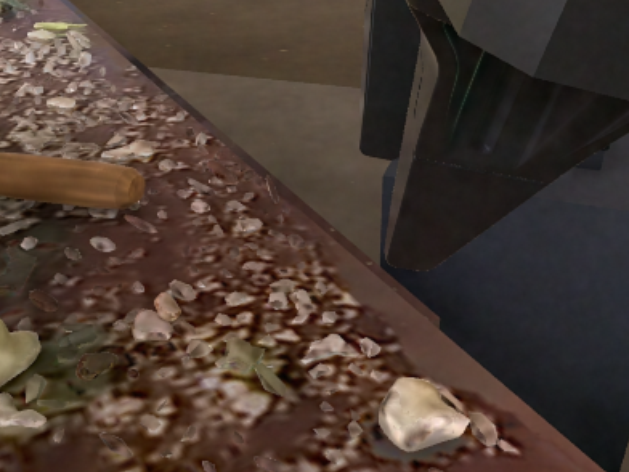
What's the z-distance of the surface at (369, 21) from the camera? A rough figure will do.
Roughly 7 inches.
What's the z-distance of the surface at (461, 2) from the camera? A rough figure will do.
Roughly 3 inches.
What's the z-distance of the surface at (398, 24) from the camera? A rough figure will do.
Roughly 7 inches.
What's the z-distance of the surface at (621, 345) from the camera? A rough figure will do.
Roughly 14 inches.
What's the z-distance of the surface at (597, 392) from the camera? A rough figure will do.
Roughly 14 inches.
